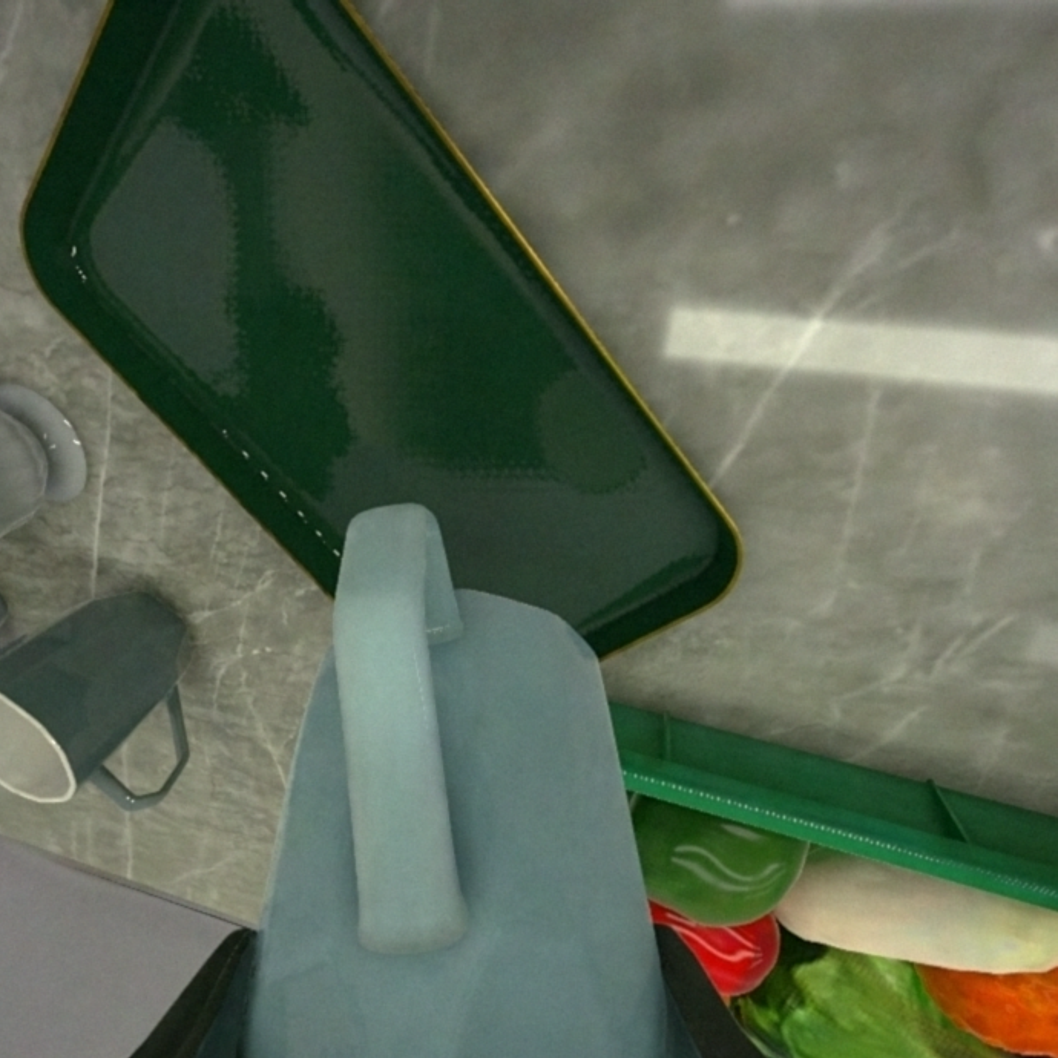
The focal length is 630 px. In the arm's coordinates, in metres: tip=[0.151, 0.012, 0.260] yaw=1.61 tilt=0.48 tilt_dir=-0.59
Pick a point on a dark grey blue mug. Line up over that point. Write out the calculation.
Dark grey blue mug: at (46, 695)
Where the gripper would land: (593, 540)
Offset right in the image ~ -0.251 m
Offset up in the image ~ -0.076 m
Image right, in the arm's axes = (cos(yaw), sin(yaw)) = (cos(1.61), sin(1.61)) = (-0.039, 0.999)
Image up, in the arm's axes = (-sin(yaw), cos(yaw)) = (-0.999, -0.039)
Move = offset right * image right + offset up * image up = -0.251 * (-0.039, 0.999) + (-0.076) * (-0.999, -0.039) = (0.086, -0.248) m
Target = tip + move = (0.151, 0.012) + (0.086, -0.248) = (0.237, -0.236) m
Distance to move = sqrt(0.086**2 + (-0.248)**2) = 0.262 m
Lined up before the move (within 0.02 m)? 0.262 >= 0.02, so no
